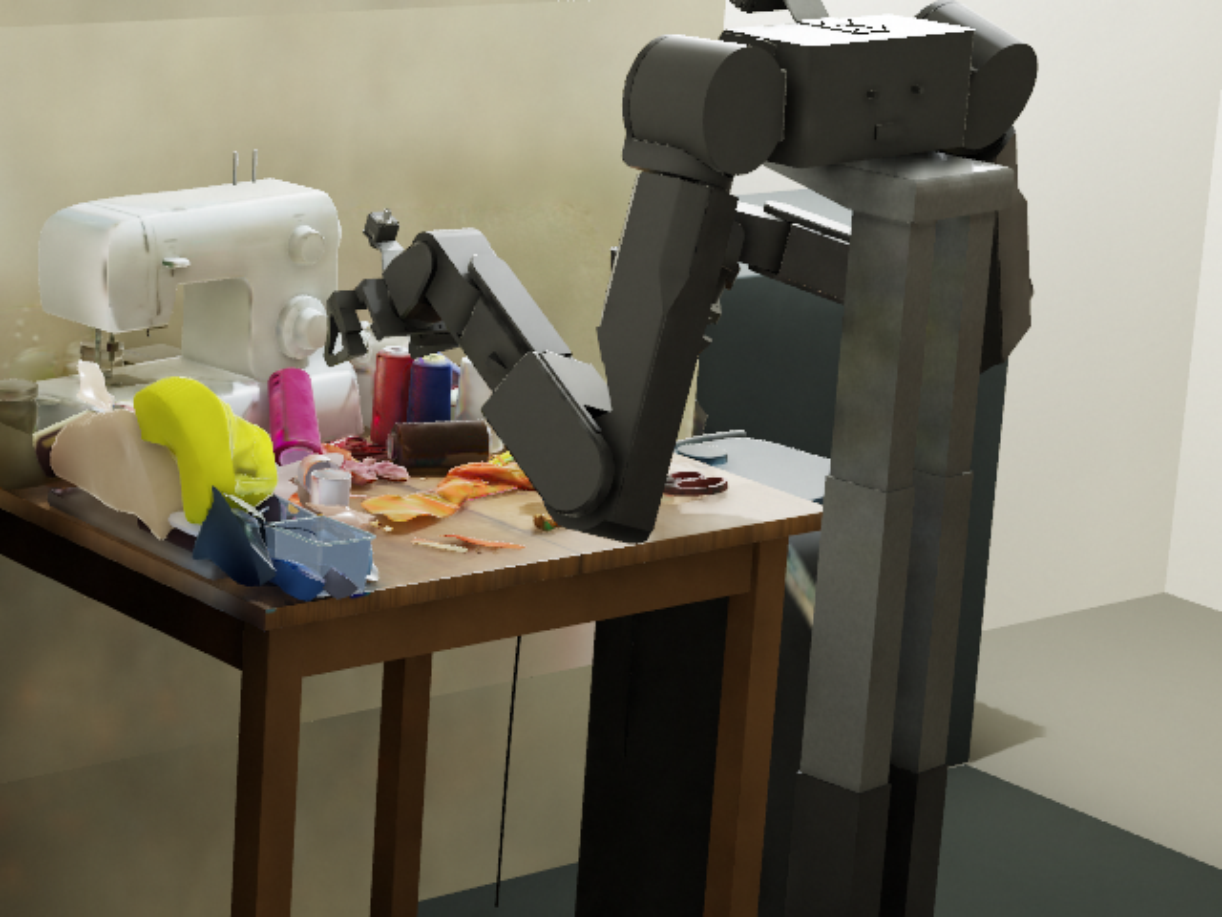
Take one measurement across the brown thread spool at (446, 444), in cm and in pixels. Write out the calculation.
Physical size ≈ 11.7 cm
Opposite edges: (388, 444), (492, 444)
Size in the image = 492 - 388 = 104 px
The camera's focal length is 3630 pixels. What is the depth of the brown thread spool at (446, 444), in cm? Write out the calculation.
Depth = focal length · physical size / size in the image = 3630 · 11.7 / 104 = 408.4 cm
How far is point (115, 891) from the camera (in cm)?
445.0
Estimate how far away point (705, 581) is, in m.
3.98
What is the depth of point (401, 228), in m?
4.50
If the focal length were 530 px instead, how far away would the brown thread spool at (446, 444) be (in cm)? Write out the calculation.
Depth = focal length · physical size / size in the image = 530 · 11.7 / 104 = 59.6 cm
